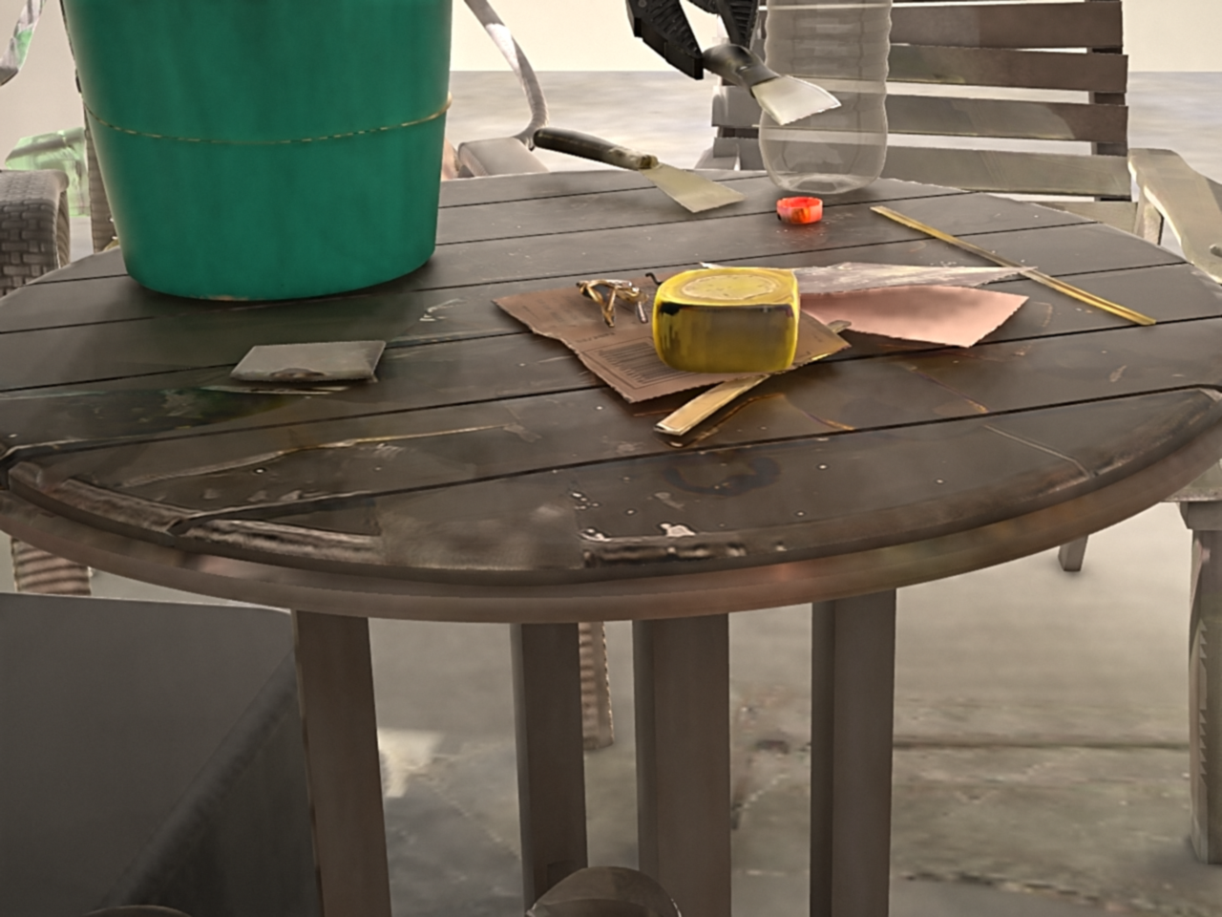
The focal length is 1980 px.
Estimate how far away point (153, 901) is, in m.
1.23
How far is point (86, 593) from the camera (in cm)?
191.5
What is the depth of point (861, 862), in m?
1.34
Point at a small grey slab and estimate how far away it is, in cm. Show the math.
Pixel: (351, 353)
Endpoints: (237, 365), (378, 359)
Apparent size = sqrt((378 - 237)^2 + (365 - 359)^2) = 141 px
Actual size ≈ 7.5 cm
Distance = focal length * actual size / apparent size = 1980 * 7.5 / 141 = 105.3 cm
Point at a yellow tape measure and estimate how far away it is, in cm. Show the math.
Pixel: (692, 320)
Endpoints: (653, 320), (797, 320)
Apparent size = 797 - 653 = 144 px
Actual size ≈ 7.6 cm
Distance = focal length * actual size / apparent size = 1980 * 7.6 / 144 = 104.5 cm
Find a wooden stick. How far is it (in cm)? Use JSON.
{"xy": [703, 406], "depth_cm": 97.1}
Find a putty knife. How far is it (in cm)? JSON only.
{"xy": [810, 97], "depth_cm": 103.1}
